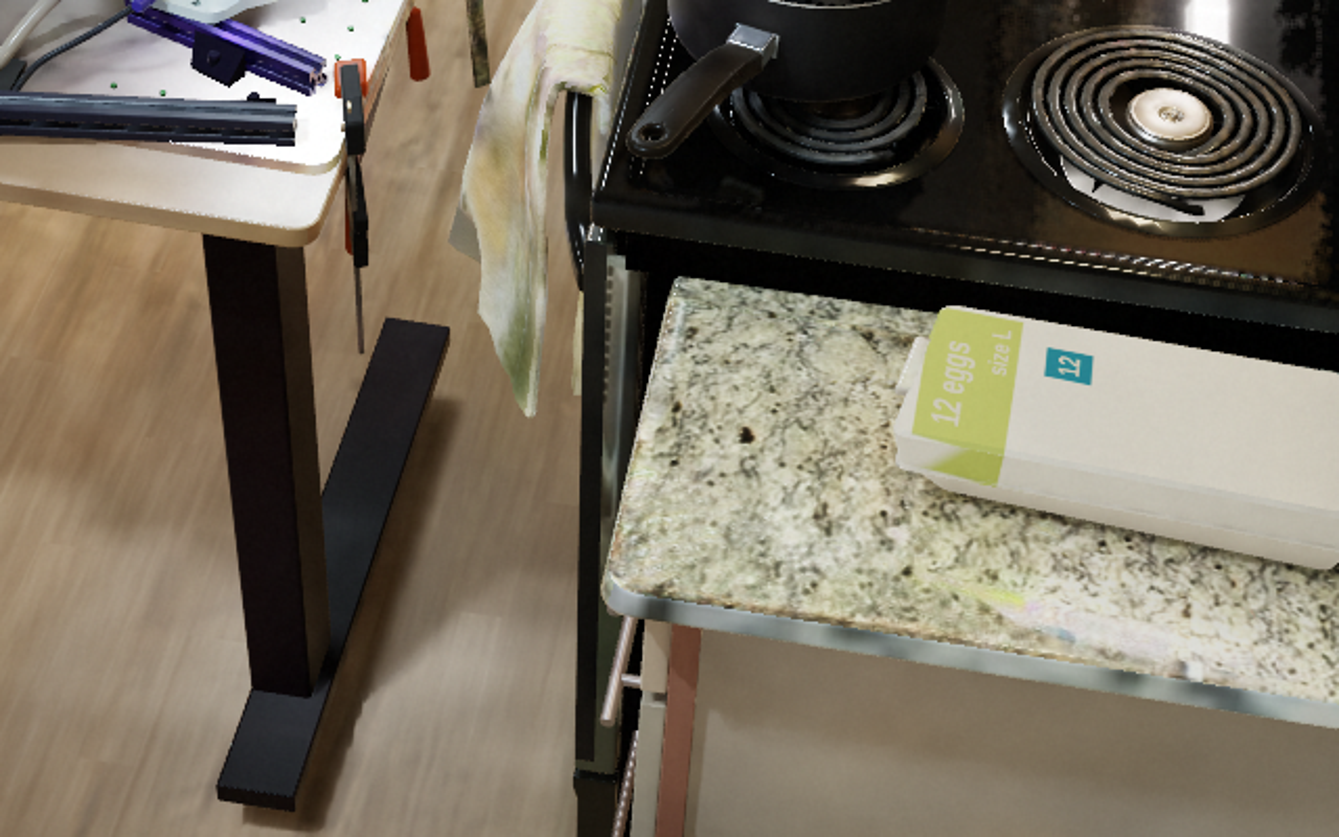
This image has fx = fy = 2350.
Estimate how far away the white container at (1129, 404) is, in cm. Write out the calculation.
Physical size ≈ 12.6 cm
Opposite edges: (1107, 525), (1141, 339)
Size in pixels = sqrt((1141 - 1107)^2 + (525 - 339)^2) = 189 px
Depth = focal length * physical size / size in pixels = 2350 * 12.6 / 189 = 156.7 cm
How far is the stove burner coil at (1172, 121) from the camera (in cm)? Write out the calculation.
Physical size ≈ 19.2 cm
Opposite edges: (1031, 88), (1297, 152)
Size in pixels = sqrt((1297 - 1031)^2 + (152 - 88)^2) = 274 px
Depth = focal length * physical size / size in pixels = 2350 * 19.2 / 274 = 164.7 cm
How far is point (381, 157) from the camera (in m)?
3.016
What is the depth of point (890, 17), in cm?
161.8
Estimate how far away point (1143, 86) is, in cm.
177.2
